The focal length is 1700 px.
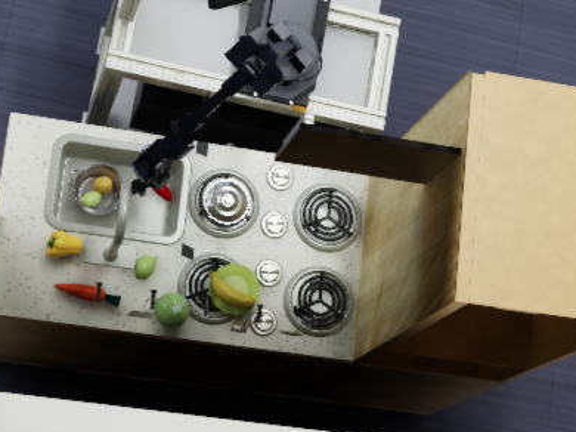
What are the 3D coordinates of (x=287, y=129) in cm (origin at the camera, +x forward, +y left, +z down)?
(353.8, 0.2, -18.0)

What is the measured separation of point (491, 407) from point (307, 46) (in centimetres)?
107.5

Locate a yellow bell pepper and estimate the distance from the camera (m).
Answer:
(74, 246), 3.191 m

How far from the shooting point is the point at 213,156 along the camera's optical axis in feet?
10.91

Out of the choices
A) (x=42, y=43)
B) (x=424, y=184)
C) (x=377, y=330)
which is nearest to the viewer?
(x=424, y=184)

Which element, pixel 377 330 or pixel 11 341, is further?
pixel 11 341

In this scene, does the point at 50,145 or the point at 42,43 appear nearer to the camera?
the point at 50,145

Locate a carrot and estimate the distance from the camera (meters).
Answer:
[81,293], 3.185 meters

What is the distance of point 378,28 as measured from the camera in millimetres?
3444

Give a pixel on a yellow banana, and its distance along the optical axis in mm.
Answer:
[231,296], 3214 mm

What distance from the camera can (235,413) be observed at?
379.0 centimetres

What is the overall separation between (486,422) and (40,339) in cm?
110.7

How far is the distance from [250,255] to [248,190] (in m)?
0.13

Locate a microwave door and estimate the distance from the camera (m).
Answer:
(403,157), 2.782 m

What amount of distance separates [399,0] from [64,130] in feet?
3.73

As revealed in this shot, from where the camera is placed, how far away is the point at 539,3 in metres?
4.17

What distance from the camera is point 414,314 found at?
9.472 feet

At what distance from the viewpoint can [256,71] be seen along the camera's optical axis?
3.01 meters

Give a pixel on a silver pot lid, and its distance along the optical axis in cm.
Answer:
(225, 196), 327.0 cm

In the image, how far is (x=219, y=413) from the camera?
378.2 centimetres

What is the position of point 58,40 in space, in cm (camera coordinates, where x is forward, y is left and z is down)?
(389.6, 52.4, -40.0)

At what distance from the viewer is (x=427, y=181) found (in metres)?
2.90

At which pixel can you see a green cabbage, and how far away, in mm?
(169, 311), 3187 mm
